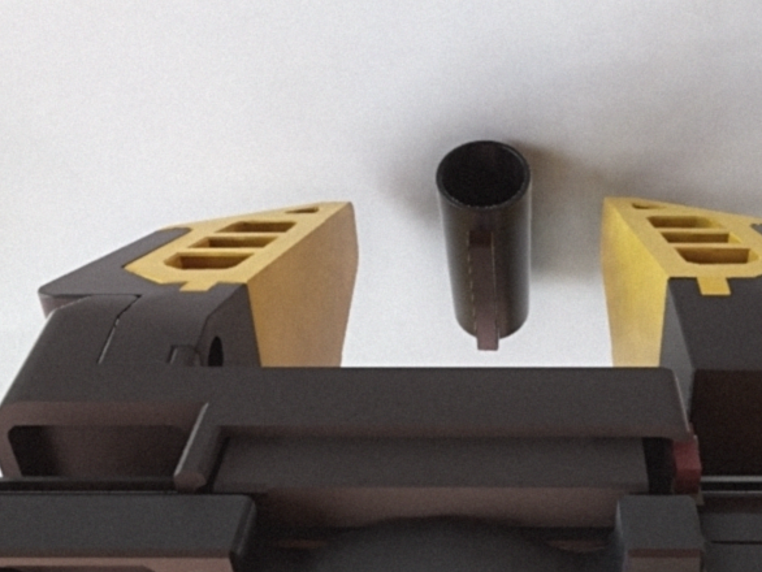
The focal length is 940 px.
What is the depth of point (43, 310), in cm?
11.4
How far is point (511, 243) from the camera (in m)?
0.17
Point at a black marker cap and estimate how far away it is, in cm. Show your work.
Location: (484, 193)
Edges: (445, 245), (530, 245)
Size in pixels = 530 - 445 = 85 px
Real size: about 1.6 cm
Depth = focal length * real size / size in pixels = 940 * 1.6 / 85 = 17.7 cm
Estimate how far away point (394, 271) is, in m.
0.20
